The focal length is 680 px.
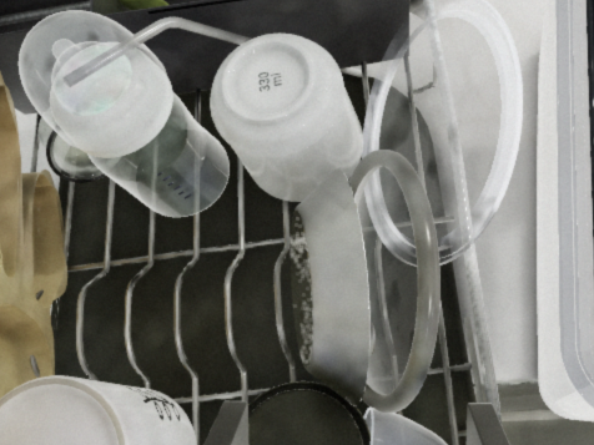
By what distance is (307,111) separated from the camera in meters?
0.38

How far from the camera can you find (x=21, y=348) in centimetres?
42.7

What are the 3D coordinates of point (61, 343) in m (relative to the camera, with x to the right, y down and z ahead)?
(-0.169, 0.087, 0.519)

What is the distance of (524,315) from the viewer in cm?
45.5

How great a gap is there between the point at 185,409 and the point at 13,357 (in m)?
0.12

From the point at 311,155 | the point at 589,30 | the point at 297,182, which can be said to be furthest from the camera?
the point at 297,182

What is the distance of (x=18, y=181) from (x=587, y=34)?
0.32 meters

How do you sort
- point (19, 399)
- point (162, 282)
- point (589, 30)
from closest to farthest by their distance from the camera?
point (589, 30)
point (19, 399)
point (162, 282)

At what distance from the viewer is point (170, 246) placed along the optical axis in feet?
1.72

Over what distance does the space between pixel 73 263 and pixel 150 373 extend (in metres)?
0.11

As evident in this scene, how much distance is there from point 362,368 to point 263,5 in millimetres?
218

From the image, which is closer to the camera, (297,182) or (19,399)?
(19,399)

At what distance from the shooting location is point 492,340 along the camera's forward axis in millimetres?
455

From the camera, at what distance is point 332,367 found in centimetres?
35.0

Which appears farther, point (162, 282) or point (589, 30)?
point (162, 282)

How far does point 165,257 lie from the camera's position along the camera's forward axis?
46.9 centimetres

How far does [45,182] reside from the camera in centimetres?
46.9

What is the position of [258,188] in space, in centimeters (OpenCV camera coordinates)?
(-2.8, -2.6, 52.3)

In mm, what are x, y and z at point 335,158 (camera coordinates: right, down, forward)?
(24, -39, 417)

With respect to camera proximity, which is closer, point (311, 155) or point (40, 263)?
point (311, 155)

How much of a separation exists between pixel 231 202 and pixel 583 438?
40.1 cm

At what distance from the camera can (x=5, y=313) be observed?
38.8 centimetres

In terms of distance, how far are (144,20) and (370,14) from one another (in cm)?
13.8
